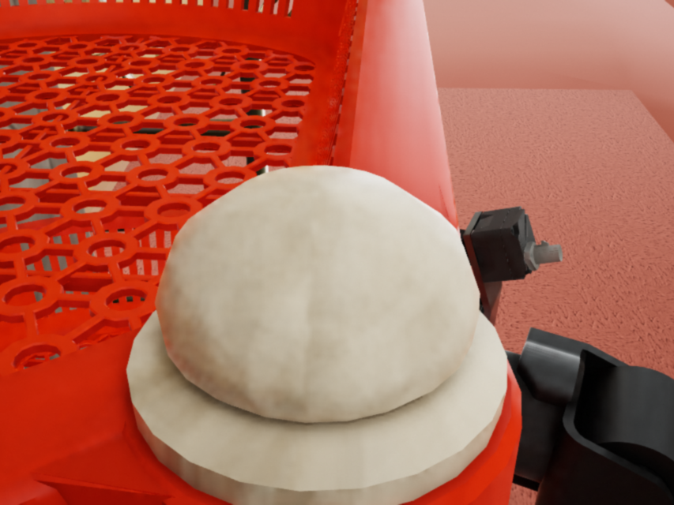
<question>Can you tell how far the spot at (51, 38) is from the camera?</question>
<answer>It's about 0.330 metres away.</answer>
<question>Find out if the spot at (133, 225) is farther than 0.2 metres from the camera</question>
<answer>yes</answer>
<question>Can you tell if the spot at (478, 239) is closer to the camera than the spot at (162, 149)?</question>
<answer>no</answer>
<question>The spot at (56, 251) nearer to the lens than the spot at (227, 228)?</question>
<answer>no</answer>
